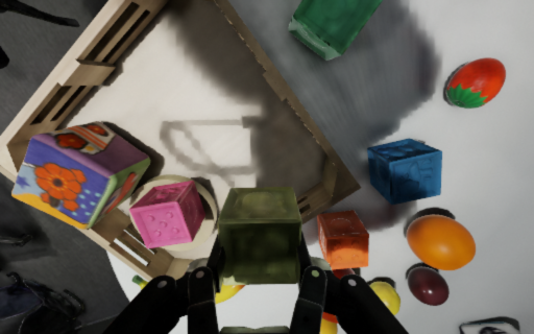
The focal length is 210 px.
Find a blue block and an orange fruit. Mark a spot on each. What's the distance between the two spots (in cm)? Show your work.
Blue block: at (418, 162), depth ≈ 22.5 cm
Orange fruit: at (438, 245), depth ≈ 25.3 cm
Gap across the image ≈ 10.8 cm
Depth gap = 25.3 - 22.5 = 2.8 cm
Distance = √(gap across the image² + depth gap²) = √(10.8² + 2.8²) = 11.2 cm
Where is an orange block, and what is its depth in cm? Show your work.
Location: (341, 253)
Edges: (341, 212), (346, 267)
Span in pixels = √((346 - 341)² + (267 - 212)²) = 55 px
Real span ≈ 7.2 cm
Depth = focal length · real span / span in pixels = 210 · 7.2 / 55 = 27.5 cm
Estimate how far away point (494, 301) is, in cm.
37.1
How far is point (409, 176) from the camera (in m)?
0.231
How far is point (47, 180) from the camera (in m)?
0.199
